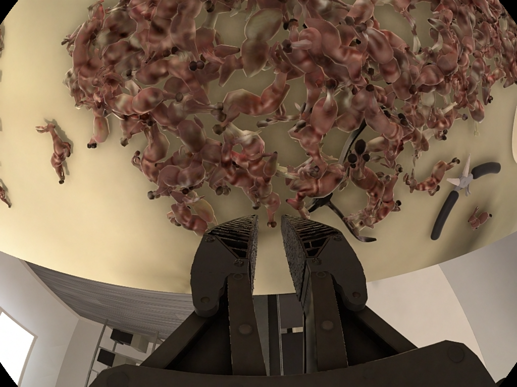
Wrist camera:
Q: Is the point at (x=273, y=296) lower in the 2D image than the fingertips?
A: Yes.
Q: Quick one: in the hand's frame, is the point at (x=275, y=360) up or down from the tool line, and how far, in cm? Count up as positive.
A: -29.8
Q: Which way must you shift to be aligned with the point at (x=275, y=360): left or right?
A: right
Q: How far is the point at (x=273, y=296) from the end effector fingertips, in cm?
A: 31.6
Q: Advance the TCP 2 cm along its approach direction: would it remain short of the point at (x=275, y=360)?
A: Yes.
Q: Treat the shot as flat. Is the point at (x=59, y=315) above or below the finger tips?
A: Below.
